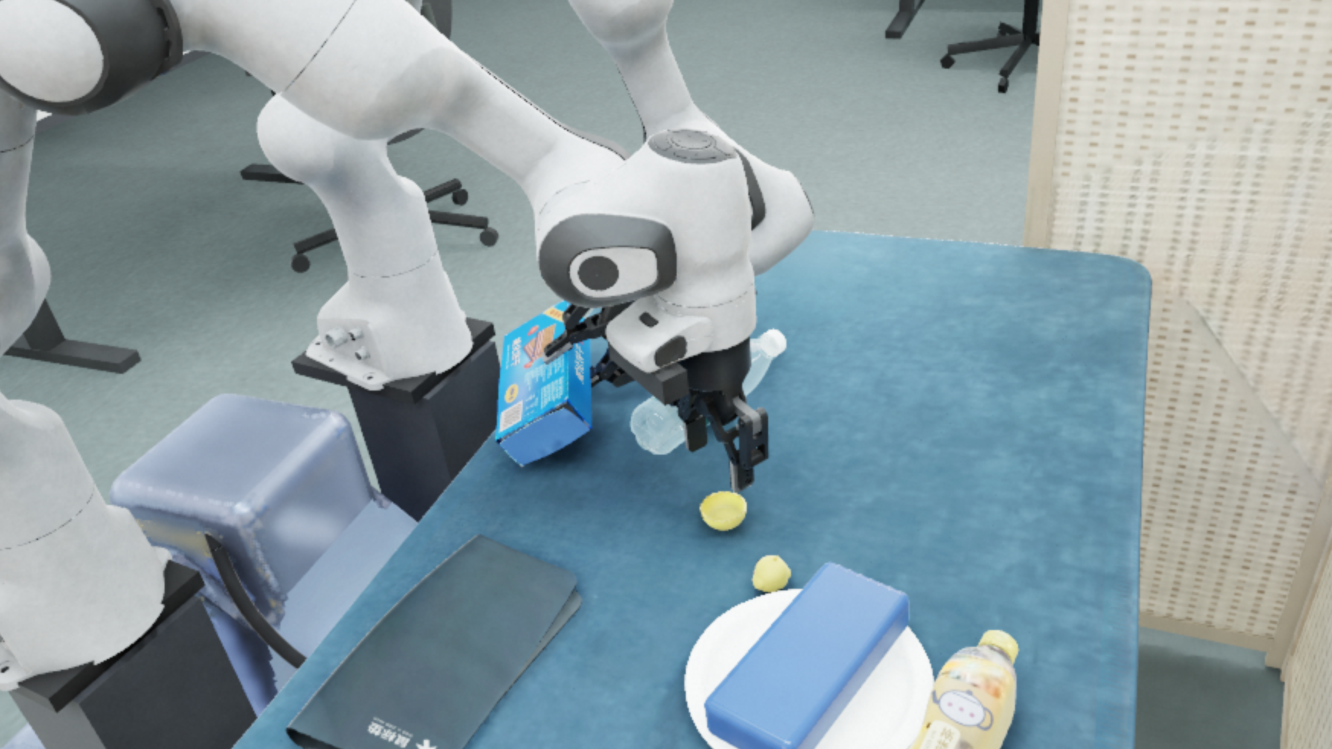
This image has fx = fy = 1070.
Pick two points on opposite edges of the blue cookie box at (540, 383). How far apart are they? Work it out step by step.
True size ≈ 10.9 cm
Edge pixels: (499, 383), (590, 383)
Size in the image = 590 − 499 = 91 px
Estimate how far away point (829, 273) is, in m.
1.494
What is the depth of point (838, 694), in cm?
83.5
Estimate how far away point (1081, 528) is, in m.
1.031
